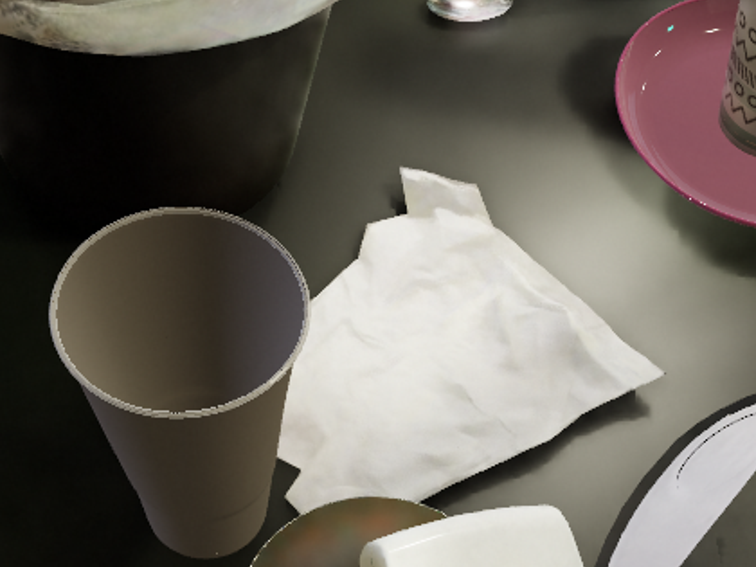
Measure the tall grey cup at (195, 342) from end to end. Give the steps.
Physical span ≈ 13.5 cm
Opposite edges: (127, 216), (271, 483)
Apparent span = √((271 − 127)² + (483 − 216)²) = 303 px
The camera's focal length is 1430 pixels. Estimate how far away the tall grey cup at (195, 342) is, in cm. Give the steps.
Depth = focal length × physical span ÷ apparent span = 1430 × 13.5 ÷ 303 = 63.7 cm
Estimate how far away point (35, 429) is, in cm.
71.5
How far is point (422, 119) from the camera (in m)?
0.843
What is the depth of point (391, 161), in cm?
82.5
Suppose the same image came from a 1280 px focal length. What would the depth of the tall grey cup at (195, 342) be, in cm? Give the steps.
Depth = focal length × physical span ÷ apparent span = 1280 × 13.5 ÷ 303 = 57.0 cm
